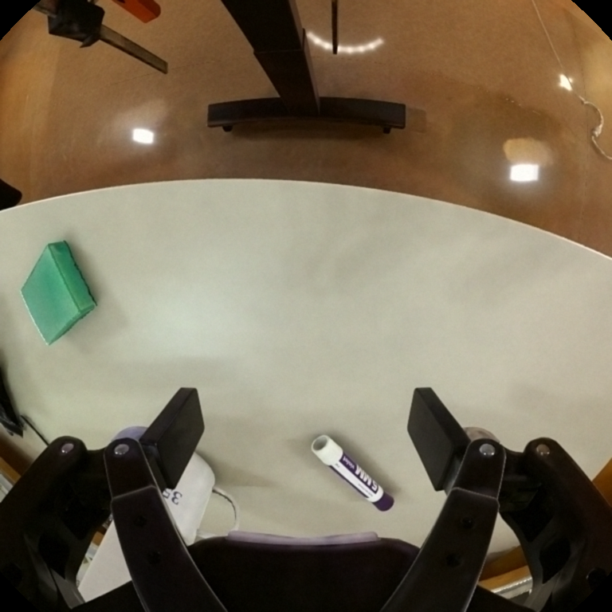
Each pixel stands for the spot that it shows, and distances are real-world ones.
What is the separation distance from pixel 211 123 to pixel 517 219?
1.08 m

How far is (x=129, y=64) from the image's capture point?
0.66m

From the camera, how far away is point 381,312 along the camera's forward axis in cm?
15.4

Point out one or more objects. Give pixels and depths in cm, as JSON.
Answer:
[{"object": "green sponge", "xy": [54, 303], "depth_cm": 15.6}, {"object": "black cloth", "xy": [8, 411], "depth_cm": 29.6}]

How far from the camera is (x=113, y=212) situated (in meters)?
0.15

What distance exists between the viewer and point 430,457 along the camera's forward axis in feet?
0.26

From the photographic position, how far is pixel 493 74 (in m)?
0.58

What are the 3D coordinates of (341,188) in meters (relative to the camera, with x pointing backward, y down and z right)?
(-0.132, -0.059, 0.018)

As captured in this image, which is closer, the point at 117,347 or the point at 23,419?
the point at 117,347

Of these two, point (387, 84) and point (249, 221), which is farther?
point (387, 84)

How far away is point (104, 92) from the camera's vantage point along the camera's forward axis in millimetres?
707

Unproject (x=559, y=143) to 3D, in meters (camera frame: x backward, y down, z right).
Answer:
(-0.631, -0.634, 0.992)

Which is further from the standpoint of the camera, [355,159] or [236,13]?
[355,159]

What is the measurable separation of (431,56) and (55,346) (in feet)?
3.88

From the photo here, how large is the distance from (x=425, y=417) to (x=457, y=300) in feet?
0.28

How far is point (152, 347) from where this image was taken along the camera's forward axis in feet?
0.60

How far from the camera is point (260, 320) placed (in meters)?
0.16

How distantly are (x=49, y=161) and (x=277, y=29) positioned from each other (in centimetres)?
140.8
